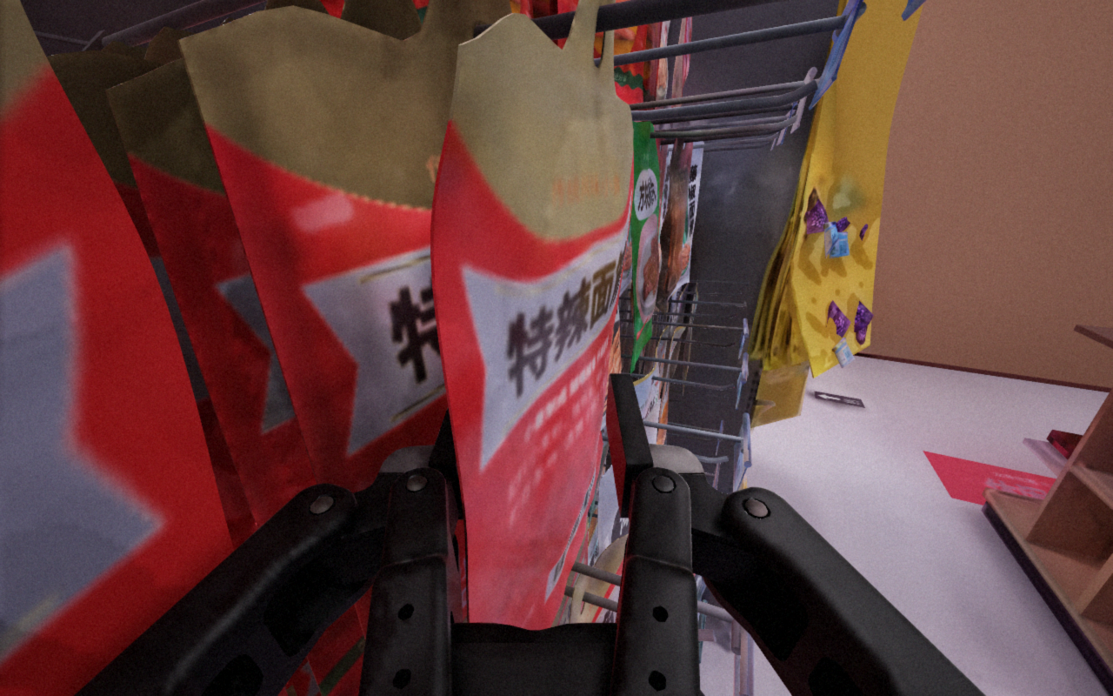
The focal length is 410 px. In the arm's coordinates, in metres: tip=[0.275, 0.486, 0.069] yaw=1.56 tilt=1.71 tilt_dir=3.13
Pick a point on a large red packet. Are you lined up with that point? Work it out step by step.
Large red packet: pixel (568, 130)
Going straight down, the gripper lands at: (545, 549)
Offset right in the image ≈ 0.005 m
Offset up in the image ≈ 0.004 m
Image right, in the arm's axes = (cos(yaw), sin(yaw)) = (cos(1.56), sin(1.56)) = (0.011, 1.000)
Image up, in the arm's axes = (-sin(yaw), cos(yaw)) = (-1.000, 0.011)
Move = offset right × image right + offset up × image up = 0.005 × (0.011, 1.000) + 0.004 × (-1.000, 0.011) = (-0.004, 0.005) m
Goal = tip + move = (0.275, 0.486) + (-0.004, 0.005) = (0.271, 0.491) m
Length of the move = √((-0.004)² + 0.005²) = 0.006 m
Lined up (within 0.02 m)? 0.006 < 0.02, so yes
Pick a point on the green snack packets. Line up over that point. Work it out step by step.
Green snack packets: pixel (640, 257)
Going straight down, the gripper lands at: (545, 549)
Offset right in the image ≈ 0.091 m
Offset up in the image ≈ 0.311 m
Image right, in the arm's axes = (cos(yaw), sin(yaw)) = (cos(1.56), sin(1.56)) = (0.011, 1.000)
Image up, in the arm's axes = (-sin(yaw), cos(yaw)) = (-1.000, 0.011)
Move = offset right × image right + offset up × image up = 0.091 × (0.011, 1.000) + 0.311 × (-1.000, 0.011) = (-0.310, 0.094) m
Goal = tip + move = (0.275, 0.486) + (-0.310, 0.094) = (-0.035, 0.580) m
Length of the move = √((-0.310)² + 0.094²) = 0.324 m
Lined up to begin with (within 0.02 m)? 0.324 ≥ 0.02, so no
